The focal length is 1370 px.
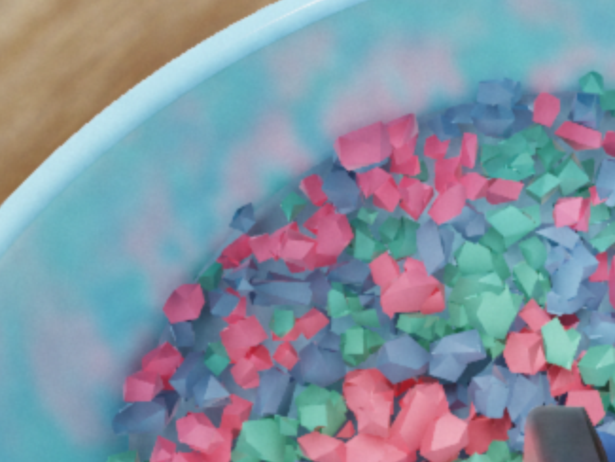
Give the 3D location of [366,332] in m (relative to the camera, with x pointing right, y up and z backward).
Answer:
(0.008, -0.014, -0.188)

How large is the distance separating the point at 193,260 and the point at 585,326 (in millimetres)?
57

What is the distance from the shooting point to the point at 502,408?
0.609ft

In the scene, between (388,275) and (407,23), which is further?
(388,275)

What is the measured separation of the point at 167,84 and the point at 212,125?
0.047ft

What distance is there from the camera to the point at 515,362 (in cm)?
18.5

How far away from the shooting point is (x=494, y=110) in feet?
0.58

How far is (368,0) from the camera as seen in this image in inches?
5.05

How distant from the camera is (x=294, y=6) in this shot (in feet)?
0.42

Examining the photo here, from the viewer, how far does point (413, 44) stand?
0.480 ft

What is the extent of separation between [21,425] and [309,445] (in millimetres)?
41

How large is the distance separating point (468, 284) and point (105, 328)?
4.8cm

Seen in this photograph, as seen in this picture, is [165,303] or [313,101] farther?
[165,303]

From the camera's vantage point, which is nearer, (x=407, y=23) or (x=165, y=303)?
(x=407, y=23)

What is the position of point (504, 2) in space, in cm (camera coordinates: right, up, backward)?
(2.0, 2.3, -13.9)

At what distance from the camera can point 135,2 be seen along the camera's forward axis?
0.640 feet

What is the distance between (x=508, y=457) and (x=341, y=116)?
5.9 cm

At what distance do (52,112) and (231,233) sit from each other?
0.117 ft

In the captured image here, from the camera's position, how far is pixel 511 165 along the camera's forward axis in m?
0.18

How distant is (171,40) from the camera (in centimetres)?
19.6

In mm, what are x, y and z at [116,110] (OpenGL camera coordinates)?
(-18, 11, -131)
